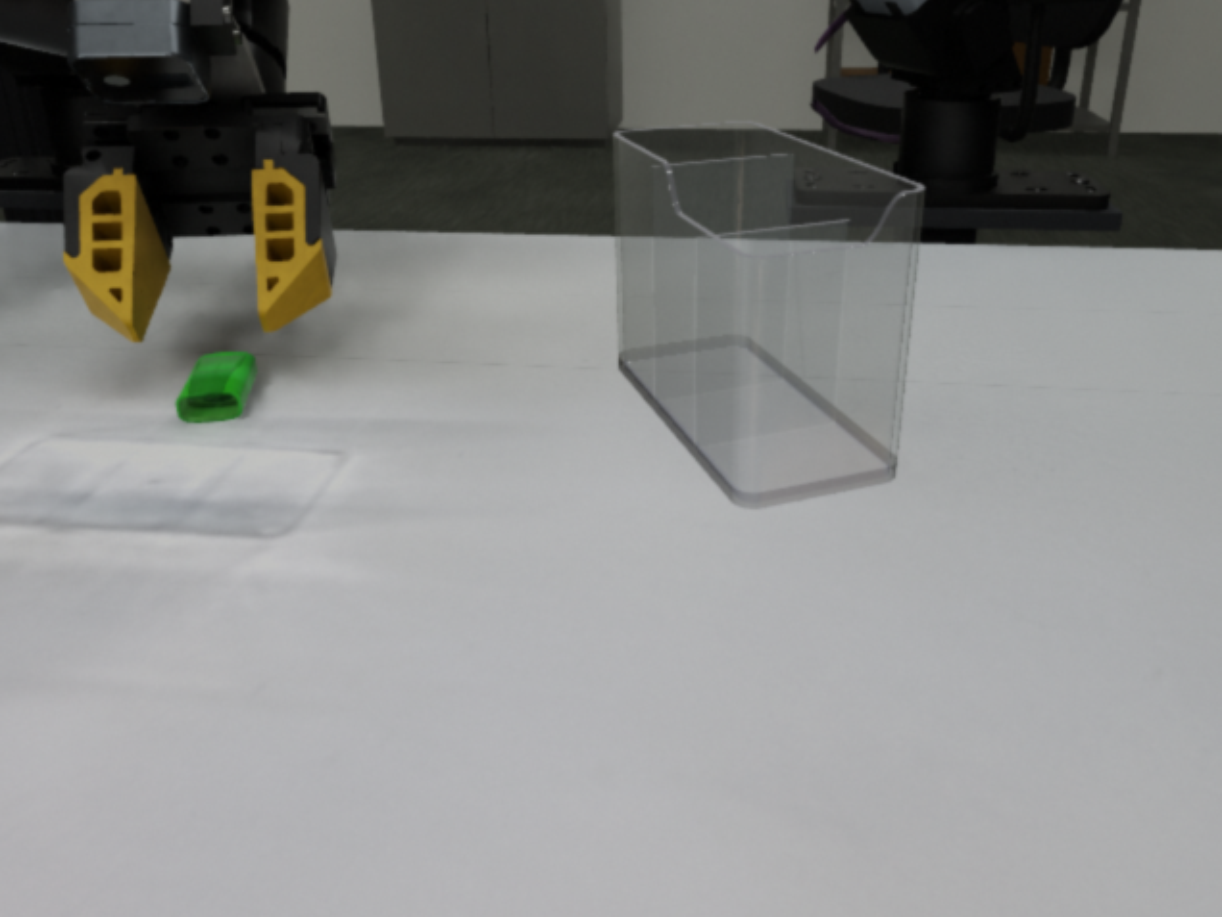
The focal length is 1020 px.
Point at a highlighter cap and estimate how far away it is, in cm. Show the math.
Location: (231, 371)
Endpoints: (190, 373), (245, 401)
Size in pixels = sqrt((245 - 190)**2 + (401 - 373)**2) = 62 px
Real size ~ 2.4 cm
Depth = focal length * real size / size in pixels = 1020 * 2.4 / 62 = 39.5 cm
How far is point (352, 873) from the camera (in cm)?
20.5
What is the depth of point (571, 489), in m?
0.343
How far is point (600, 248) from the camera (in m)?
0.598
